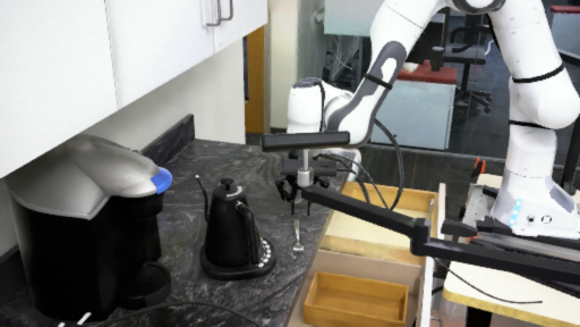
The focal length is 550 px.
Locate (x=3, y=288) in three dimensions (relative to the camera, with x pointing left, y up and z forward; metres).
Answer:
(0.624, -0.273, 1.209)

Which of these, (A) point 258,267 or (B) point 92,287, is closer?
(B) point 92,287

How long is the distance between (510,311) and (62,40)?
3.388ft

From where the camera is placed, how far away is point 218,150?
2011 millimetres

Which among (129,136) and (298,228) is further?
(129,136)

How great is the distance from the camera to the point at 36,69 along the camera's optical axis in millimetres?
802

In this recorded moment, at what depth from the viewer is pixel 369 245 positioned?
5.233 ft

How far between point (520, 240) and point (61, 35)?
1.14 m

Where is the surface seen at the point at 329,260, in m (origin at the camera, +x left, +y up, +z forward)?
(-0.111, -0.274, 1.568)

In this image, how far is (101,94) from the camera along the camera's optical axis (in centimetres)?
96.5

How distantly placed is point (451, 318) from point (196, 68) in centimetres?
160.7

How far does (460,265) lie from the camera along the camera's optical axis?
1341 millimetres

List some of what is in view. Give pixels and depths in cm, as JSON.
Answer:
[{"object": "black gooseneck kettle", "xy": [225, 242], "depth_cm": 127.9}]

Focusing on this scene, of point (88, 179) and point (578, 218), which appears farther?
point (578, 218)

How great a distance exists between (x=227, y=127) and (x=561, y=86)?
1553 millimetres

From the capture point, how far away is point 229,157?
195.7 centimetres

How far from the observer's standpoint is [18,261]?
124.5 centimetres

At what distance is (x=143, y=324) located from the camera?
1.16 metres
